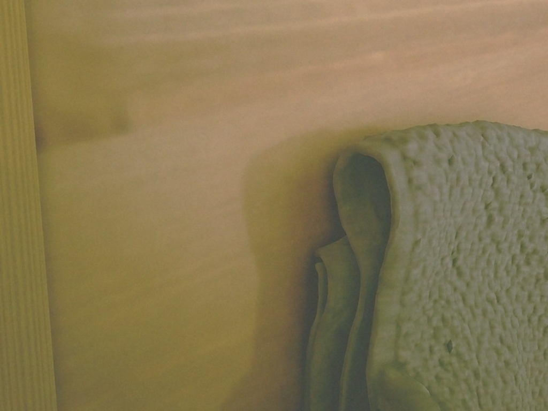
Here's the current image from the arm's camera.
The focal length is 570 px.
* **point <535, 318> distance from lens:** 17.3 cm
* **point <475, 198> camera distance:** 15.0 cm
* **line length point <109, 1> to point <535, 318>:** 14.9 cm
